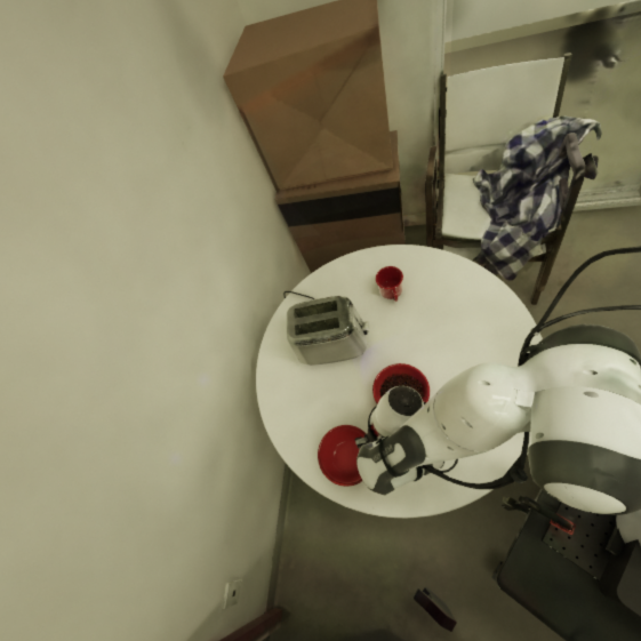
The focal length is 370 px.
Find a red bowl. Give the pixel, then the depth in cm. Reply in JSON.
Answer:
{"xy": [377, 383], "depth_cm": 113.8}

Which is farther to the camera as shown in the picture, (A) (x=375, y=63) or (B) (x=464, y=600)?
(B) (x=464, y=600)

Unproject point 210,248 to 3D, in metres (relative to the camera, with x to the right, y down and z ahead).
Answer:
(-0.355, -0.233, 1.176)

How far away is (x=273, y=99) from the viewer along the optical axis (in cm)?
129.4

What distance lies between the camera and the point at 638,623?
0.746 metres

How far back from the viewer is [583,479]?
1.218 ft

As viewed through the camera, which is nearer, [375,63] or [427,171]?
[375,63]

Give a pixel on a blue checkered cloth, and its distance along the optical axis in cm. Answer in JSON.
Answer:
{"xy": [520, 206], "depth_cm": 151.2}

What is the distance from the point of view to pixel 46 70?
656 mm

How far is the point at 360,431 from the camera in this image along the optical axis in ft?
3.513

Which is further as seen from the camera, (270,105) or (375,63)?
(270,105)

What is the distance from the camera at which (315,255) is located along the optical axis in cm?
200.6

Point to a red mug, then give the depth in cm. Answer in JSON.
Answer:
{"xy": [391, 278], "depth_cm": 132.7}

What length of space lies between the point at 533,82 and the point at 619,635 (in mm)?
1710

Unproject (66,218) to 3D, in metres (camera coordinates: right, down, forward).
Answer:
(-0.489, -0.196, 0.693)

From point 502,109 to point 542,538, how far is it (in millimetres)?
1558

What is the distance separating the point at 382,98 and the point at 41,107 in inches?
41.12

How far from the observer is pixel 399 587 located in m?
1.545

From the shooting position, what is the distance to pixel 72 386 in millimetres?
702

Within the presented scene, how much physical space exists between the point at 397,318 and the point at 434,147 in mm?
815

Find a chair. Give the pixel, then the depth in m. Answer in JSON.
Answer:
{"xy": [510, 89], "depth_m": 1.502}

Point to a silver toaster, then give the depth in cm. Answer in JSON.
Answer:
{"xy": [325, 344], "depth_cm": 111.3}
